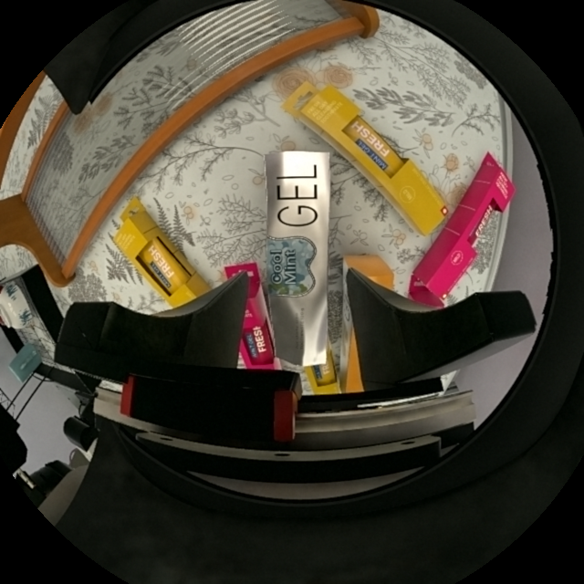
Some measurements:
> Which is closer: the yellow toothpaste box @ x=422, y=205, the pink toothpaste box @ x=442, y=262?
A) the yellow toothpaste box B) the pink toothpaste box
A
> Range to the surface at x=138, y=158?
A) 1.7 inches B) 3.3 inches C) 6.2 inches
C
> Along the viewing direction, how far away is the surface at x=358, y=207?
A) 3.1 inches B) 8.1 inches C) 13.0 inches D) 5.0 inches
B
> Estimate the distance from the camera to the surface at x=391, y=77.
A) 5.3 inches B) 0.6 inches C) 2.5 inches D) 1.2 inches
A
